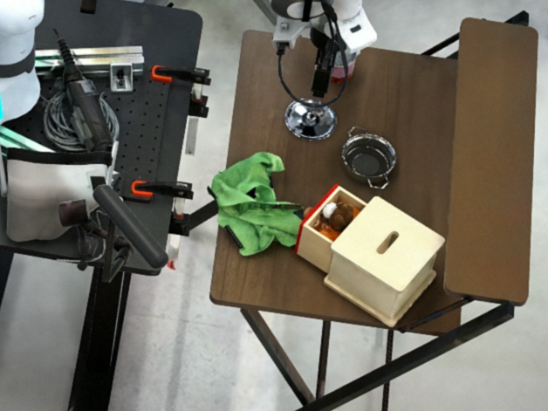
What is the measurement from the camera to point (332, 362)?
5.365m

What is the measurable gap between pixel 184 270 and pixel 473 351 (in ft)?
2.065

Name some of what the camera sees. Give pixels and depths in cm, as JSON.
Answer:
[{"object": "metal pot", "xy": [371, 154], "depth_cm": 479.7}, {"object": "wooden box", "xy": [371, 250], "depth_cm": 453.3}, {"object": "enabling switch", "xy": [91, 111], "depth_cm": 461.7}, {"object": "green towel", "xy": [259, 231], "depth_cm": 463.7}]

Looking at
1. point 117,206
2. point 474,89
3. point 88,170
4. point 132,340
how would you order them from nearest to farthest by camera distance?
point 117,206, point 88,170, point 474,89, point 132,340

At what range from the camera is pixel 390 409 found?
17.434 feet

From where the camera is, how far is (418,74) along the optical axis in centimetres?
492.4

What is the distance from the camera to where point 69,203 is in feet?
14.148

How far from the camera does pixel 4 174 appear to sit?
174.63 inches

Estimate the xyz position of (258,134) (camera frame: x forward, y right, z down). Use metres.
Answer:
(4.794, -0.028, -0.131)

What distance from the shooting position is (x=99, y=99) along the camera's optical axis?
464.4 centimetres

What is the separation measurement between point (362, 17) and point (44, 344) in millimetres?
1123

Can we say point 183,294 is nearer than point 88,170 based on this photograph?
No

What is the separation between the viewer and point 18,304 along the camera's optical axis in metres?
5.362

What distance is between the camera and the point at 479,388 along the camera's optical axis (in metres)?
5.367

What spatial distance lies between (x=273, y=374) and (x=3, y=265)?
600 millimetres

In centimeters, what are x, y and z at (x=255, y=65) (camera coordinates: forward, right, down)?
(489.1, -3.5, -26.5)

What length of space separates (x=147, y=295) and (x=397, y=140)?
82.6cm

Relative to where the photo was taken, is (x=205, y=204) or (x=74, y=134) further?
(x=205, y=204)
